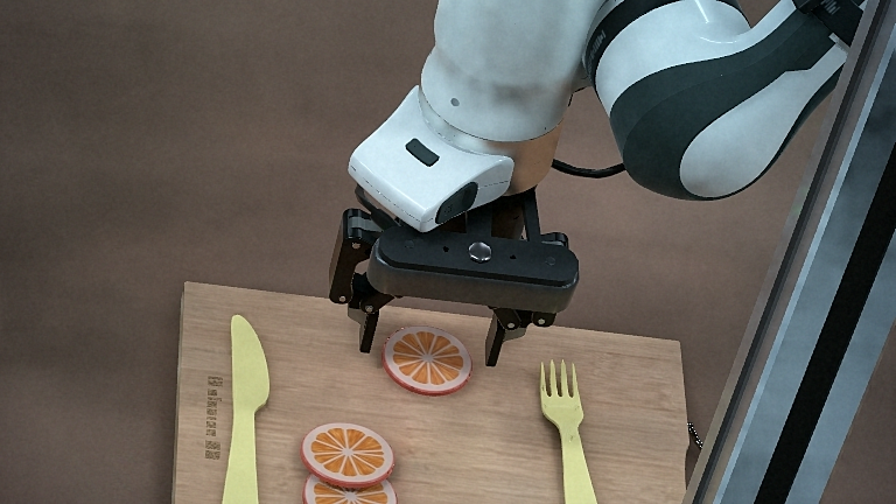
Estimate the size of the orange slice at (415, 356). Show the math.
Actual size ≈ 5.8 cm
Endpoints: (383, 346), (469, 375)
Apparent size = √((469 − 383)² + (375 − 346)²) = 91 px
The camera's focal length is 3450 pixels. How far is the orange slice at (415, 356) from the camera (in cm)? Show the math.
Distance = focal length × actual size ÷ apparent size = 3450 × 5.8 ÷ 91 = 219.9 cm
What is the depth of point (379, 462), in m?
2.118
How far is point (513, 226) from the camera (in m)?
2.072
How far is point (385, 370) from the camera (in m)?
2.187
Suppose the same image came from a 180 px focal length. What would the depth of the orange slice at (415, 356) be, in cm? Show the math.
Distance = focal length × actual size ÷ apparent size = 180 × 5.8 ÷ 91 = 11.5 cm
